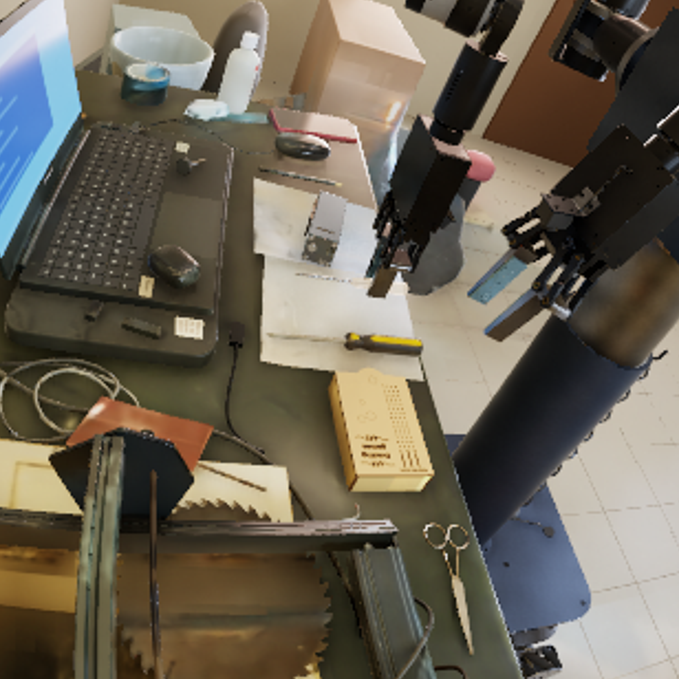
When the black laser engraver machine seen at 135,510 and the black laptop seen at 73,243 are compared by distance to the camera, the closer is the black laser engraver machine.
The camera sees the wooden box seen at 395,450 at a depth of 60 cm.
Point 477,329 appears at a camera distance of 212 cm.
The straight-line distance between the wooden box seen at 395,450 and the black laser engraver machine seen at 135,510 is 27 cm.
A string stretched from point 419,322 to point 241,435 would measure 150 cm.
Depth-wise, point 241,435 exceeds point 122,640 by 20 cm.
Along the camera's viewing axis, point 234,270 is 77 cm out.
In this image, the depth of point 419,322 is roughly 205 cm.
